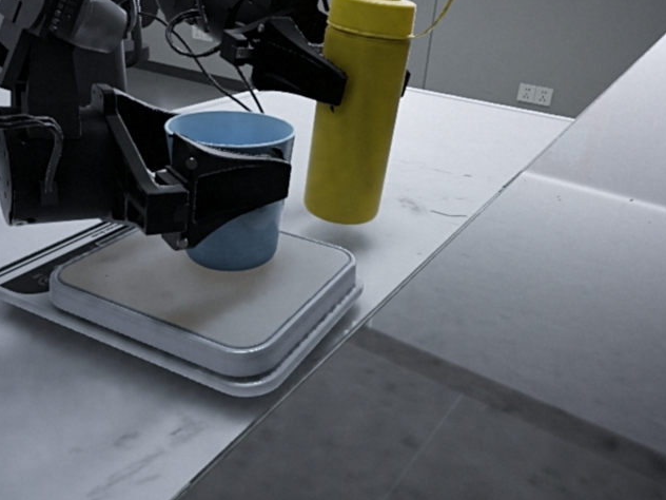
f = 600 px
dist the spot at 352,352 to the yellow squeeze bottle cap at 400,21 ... 27.6cm
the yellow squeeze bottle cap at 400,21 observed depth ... 40.5cm
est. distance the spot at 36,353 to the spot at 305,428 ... 23.2cm
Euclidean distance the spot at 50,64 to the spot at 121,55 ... 55.0cm
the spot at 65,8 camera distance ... 23.4cm
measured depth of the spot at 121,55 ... 76.7cm
